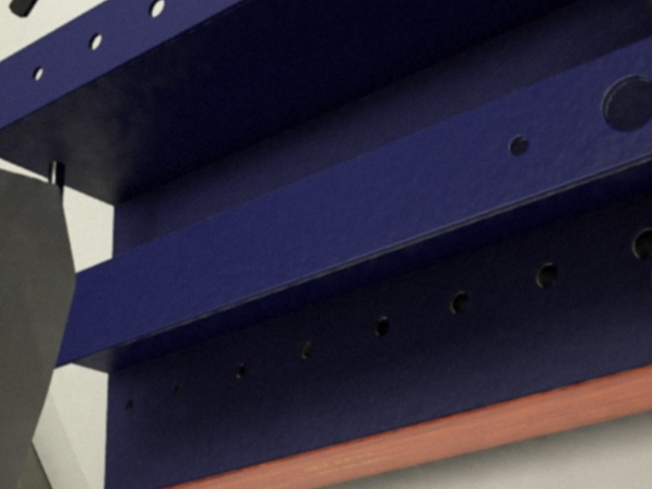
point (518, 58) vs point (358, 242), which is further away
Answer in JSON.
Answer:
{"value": "point (518, 58)"}
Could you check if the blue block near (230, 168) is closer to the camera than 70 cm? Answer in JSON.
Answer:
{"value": true}
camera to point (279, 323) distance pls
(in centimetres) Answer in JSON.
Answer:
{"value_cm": 28.7}
